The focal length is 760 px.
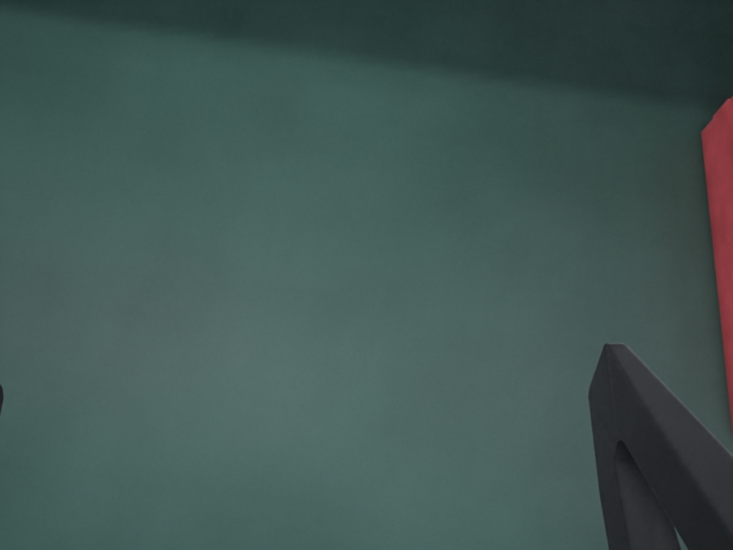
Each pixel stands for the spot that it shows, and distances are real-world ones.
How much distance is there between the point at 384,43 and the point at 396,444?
438 mm

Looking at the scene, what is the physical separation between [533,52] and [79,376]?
0.591 meters

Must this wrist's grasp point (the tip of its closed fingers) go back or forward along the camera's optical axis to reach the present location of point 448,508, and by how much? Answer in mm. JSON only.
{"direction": "forward", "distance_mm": 593}

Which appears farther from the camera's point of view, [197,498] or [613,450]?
[197,498]

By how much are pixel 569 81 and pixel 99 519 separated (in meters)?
0.658

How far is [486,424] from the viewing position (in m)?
0.739

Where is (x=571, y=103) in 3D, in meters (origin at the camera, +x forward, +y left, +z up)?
(0.827, -0.222, 0.185)

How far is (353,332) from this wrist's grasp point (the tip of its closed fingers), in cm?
64.3

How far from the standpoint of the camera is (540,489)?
28.38 inches

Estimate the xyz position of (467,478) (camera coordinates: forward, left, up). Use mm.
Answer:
(726, -96, -193)

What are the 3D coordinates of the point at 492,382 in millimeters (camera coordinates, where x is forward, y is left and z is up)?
(749, -124, -106)

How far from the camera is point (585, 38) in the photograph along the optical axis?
0.847m

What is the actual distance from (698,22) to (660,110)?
0.119 m

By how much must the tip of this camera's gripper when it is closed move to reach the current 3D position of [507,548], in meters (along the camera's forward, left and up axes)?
(0.582, -0.142, -0.238)

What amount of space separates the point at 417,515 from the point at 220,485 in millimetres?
189

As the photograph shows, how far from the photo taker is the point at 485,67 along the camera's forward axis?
0.842 m

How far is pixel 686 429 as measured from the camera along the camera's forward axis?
0.099 meters

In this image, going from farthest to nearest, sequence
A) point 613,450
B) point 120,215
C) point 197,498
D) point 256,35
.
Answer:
1. point 256,35
2. point 120,215
3. point 197,498
4. point 613,450

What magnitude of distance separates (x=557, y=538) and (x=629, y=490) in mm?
645

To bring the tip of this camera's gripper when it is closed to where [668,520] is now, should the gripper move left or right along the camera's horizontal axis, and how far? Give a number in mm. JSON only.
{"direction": "right", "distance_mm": 57}

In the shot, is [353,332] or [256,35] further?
[256,35]

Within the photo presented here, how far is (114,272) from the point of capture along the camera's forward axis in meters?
0.793

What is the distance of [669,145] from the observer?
810 millimetres

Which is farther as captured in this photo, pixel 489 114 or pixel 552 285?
pixel 489 114

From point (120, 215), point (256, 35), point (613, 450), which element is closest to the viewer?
point (613, 450)

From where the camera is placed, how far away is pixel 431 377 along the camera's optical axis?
0.753 meters

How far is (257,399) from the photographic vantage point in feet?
2.469
